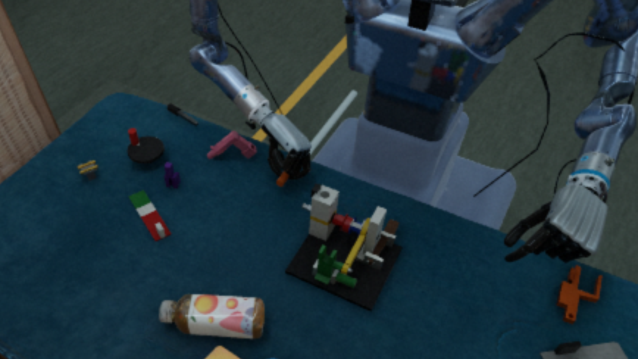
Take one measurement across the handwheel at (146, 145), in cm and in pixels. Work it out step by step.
Real size ≈ 8.3 cm
Edges: (129, 145), (164, 147)
Size in pixels = √((164 − 129)² + (147 − 145)²) = 35 px
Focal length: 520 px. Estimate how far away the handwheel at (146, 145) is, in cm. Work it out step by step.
Depth = focal length × real size / size in pixels = 520 × 8.3 / 35 = 123.3 cm
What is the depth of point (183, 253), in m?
1.04
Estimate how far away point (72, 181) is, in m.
1.18
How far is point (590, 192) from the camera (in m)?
0.78
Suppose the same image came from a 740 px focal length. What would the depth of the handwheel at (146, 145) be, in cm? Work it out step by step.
Depth = focal length × real size / size in pixels = 740 × 8.3 / 35 = 175.5 cm
